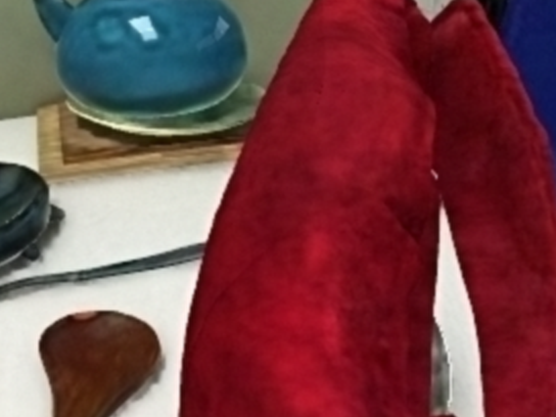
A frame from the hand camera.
| range to the blue kettle at (113, 52) | 44.4cm. |
| range to the brown wooden spoon at (109, 366) | 27.9cm. |
| range to pixel (366, 37) | 13.5cm. |
| range to the red cloth at (338, 193) | 10.7cm. |
